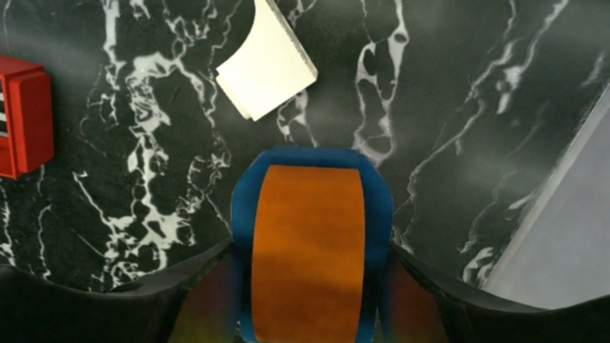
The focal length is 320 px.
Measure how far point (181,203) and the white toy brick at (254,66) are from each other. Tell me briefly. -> Estimated: 12.4 cm.
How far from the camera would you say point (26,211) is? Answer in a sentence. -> It's roughly 24.3 cm from the lens.
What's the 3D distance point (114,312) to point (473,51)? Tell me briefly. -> Just about 19.5 cm.
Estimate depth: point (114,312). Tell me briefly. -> About 5.3 cm.
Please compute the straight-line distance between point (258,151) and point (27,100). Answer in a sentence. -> It's about 13.3 cm.
